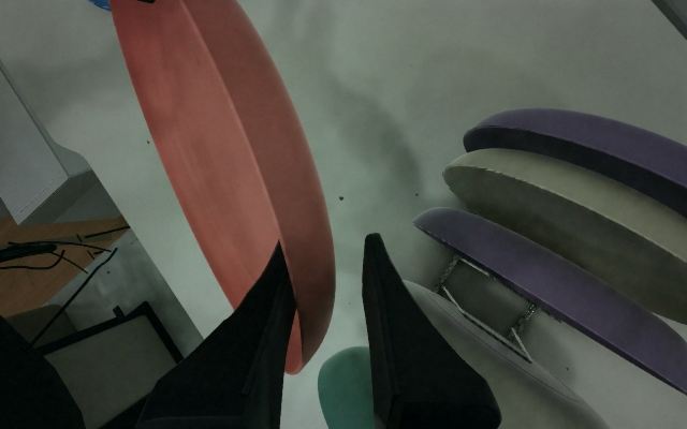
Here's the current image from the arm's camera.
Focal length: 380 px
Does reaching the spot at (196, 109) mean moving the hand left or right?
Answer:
Left
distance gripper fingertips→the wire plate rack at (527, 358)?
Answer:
Approximately 21.1 cm
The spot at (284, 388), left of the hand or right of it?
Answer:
Left
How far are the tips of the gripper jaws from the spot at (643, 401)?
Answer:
Approximately 38.8 cm
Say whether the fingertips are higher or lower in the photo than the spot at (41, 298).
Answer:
Higher
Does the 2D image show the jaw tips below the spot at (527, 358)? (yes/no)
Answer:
No
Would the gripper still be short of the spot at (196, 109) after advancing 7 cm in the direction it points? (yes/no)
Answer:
Yes
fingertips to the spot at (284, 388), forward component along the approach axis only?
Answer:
Approximately 10.7 cm
